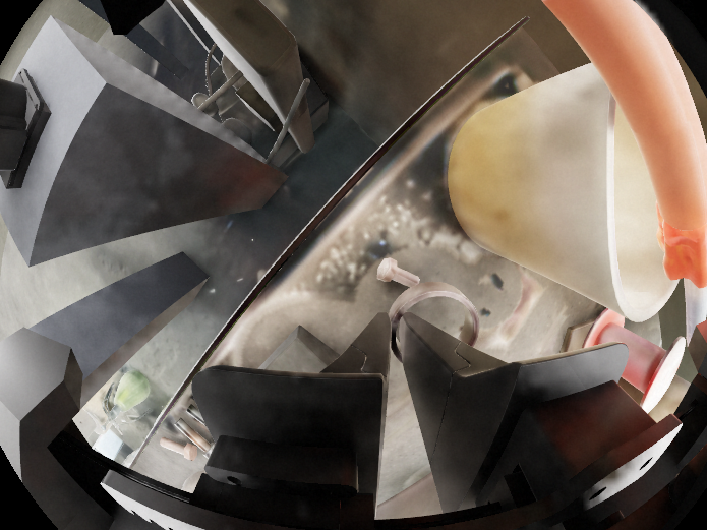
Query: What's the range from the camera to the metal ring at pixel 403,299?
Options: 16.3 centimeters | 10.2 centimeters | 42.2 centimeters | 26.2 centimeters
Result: 10.2 centimeters
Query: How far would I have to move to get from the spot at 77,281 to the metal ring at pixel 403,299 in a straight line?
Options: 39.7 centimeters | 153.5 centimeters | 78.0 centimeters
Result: 153.5 centimeters
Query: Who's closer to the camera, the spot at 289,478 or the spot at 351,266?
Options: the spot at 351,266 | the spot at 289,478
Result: the spot at 289,478
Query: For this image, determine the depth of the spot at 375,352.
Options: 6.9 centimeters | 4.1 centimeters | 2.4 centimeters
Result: 6.9 centimeters
